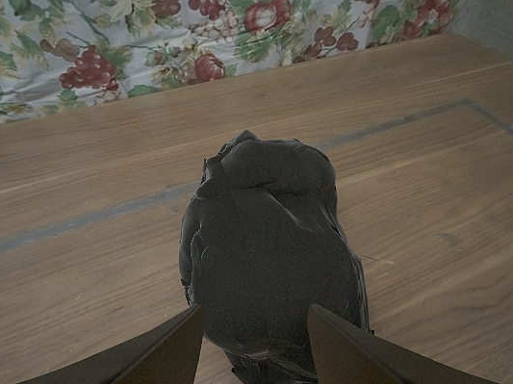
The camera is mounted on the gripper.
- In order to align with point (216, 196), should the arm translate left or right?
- Left, no doubt.
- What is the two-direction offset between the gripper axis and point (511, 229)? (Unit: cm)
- Move the gripper 34.0 centimetres right and 13.7 centimetres down.
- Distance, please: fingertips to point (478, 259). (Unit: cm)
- It's 36.5 centimetres.
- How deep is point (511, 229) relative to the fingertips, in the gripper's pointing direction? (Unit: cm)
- Approximately 22.4 centimetres.
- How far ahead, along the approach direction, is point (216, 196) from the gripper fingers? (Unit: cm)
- 15.2 centimetres.
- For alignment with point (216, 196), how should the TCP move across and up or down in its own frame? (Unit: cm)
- To line the gripper up with point (216, 196) in its own frame, it should move 3.7 centimetres left and 4.1 centimetres down.
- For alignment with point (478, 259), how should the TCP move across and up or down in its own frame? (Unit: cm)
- The alignment correction needed for point (478, 259) in the end effector's frame is 27.6 centimetres right and 15.2 centimetres down.
